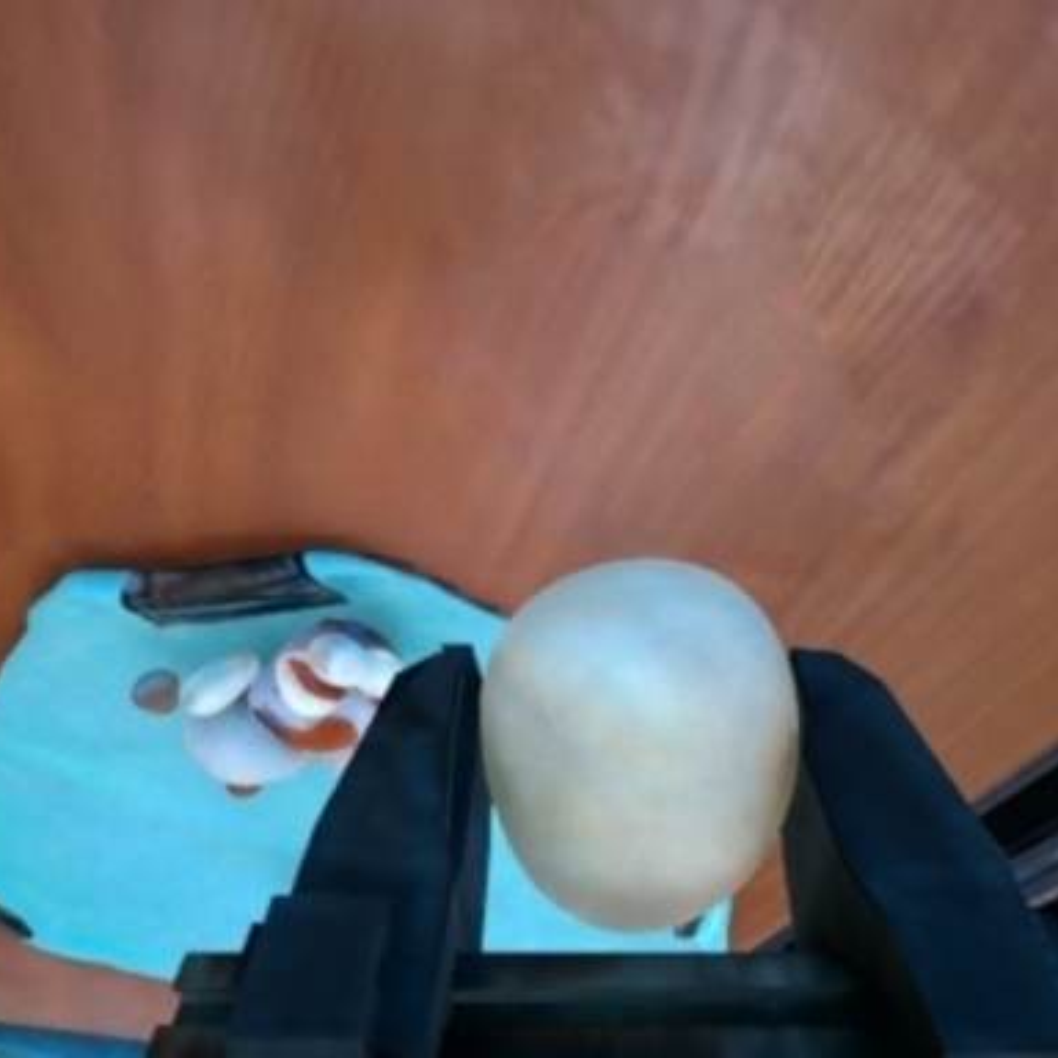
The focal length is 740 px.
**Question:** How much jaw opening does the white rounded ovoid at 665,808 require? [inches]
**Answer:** 1.5 in

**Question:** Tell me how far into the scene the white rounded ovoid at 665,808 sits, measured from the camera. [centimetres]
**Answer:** 8.3 cm

